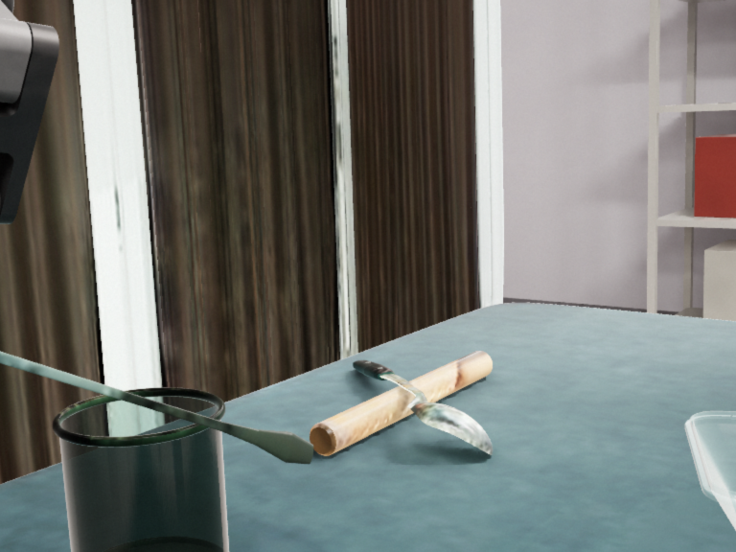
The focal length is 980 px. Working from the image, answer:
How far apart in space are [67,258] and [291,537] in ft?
2.062

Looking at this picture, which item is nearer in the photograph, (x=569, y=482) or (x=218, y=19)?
(x=569, y=482)

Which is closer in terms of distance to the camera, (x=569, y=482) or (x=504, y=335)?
(x=569, y=482)

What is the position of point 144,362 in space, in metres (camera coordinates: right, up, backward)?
(-0.270, -0.105, -1.175)

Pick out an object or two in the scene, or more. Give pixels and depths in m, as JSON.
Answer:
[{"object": "wooden rolling pin", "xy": [378, 411], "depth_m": 0.744}, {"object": "long thin utensil", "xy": [290, 444], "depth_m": 0.378}, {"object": "silver utensil", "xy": [449, 417], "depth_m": 0.683}]

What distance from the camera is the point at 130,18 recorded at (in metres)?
1.118

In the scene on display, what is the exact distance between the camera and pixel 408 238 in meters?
1.323

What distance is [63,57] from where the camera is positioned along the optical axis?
1078 millimetres

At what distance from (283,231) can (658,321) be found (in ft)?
1.428

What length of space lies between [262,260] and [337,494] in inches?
21.02

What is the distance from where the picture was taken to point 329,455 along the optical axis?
2.325 ft

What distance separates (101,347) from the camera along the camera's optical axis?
3.761 feet

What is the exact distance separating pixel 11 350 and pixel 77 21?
37.0 centimetres

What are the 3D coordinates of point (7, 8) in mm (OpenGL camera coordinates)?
(-96, 71, -259)

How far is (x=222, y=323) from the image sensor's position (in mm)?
1160

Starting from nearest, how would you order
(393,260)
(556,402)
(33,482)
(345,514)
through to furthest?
(345,514)
(33,482)
(556,402)
(393,260)

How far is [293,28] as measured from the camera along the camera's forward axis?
1080 millimetres

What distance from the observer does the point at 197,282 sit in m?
1.160
